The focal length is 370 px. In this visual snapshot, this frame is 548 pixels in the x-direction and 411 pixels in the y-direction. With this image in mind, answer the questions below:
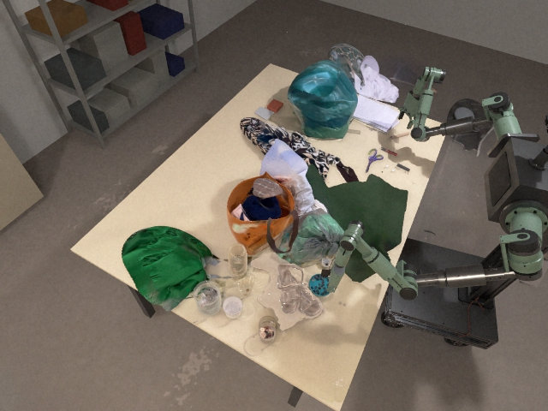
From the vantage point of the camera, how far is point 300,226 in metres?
1.588

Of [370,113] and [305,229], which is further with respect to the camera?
[370,113]

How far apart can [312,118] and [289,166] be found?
2.267ft

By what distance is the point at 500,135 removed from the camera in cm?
161.7

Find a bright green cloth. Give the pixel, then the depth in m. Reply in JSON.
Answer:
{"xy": [178, 263], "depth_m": 1.503}

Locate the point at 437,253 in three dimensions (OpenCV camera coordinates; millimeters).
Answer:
(1024, 297, 2285)

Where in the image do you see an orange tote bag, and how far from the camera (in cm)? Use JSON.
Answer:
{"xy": [244, 235], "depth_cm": 150.5}

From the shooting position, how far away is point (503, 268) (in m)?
1.246

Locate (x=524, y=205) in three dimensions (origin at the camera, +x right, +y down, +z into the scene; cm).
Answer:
(89.8, 0.2, 131.1)

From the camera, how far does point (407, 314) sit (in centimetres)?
202.3

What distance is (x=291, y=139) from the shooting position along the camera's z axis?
81.10 inches

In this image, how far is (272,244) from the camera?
1.409m

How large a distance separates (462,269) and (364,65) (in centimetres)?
182.5

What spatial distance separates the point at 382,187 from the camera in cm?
193.4

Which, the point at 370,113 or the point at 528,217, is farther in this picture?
the point at 370,113

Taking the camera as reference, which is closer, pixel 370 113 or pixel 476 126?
pixel 476 126

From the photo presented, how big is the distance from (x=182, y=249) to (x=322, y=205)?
0.690 metres

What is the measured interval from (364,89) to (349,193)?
1.000 m

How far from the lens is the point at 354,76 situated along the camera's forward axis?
2.554m

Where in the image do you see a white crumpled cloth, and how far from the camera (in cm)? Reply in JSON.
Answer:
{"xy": [369, 71], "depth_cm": 259.0}
